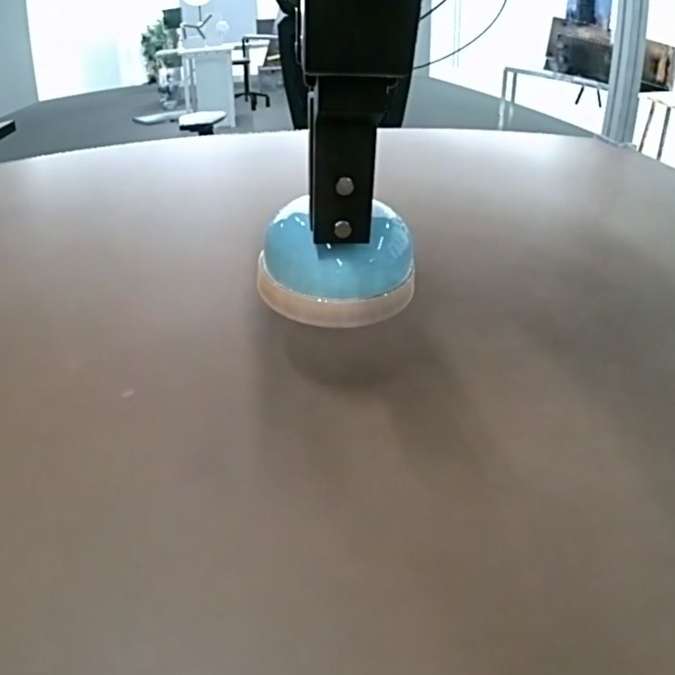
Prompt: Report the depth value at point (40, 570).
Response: Around 131 mm.

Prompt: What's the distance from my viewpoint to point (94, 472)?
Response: Looks like 168 mm.

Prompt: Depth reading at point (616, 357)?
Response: It's about 234 mm away.

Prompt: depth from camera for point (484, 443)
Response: Approximately 191 mm.

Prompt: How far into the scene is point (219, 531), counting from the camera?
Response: Approximately 154 mm.

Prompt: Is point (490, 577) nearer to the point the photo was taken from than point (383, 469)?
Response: yes

